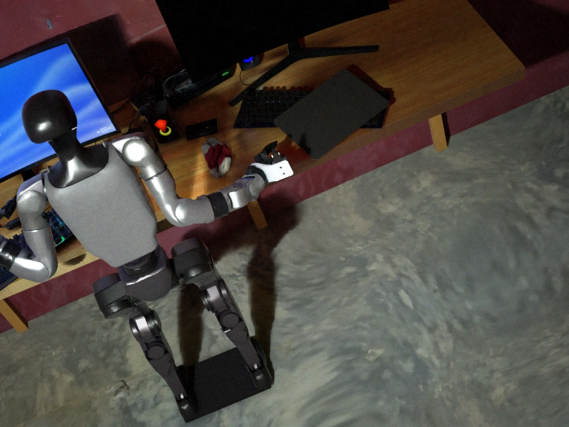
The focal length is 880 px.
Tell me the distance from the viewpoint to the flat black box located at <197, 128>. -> ~2.57 meters
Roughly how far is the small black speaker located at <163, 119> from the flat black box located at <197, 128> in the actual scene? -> ~0.11 meters
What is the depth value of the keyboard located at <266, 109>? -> ~2.53 meters
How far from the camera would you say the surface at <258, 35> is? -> ~2.54 meters
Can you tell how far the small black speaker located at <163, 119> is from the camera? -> ~2.52 meters
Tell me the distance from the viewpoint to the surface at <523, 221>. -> ~2.98 meters
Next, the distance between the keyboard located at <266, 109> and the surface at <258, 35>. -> ~0.21 meters
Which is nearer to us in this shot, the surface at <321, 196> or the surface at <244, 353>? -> the surface at <244, 353>
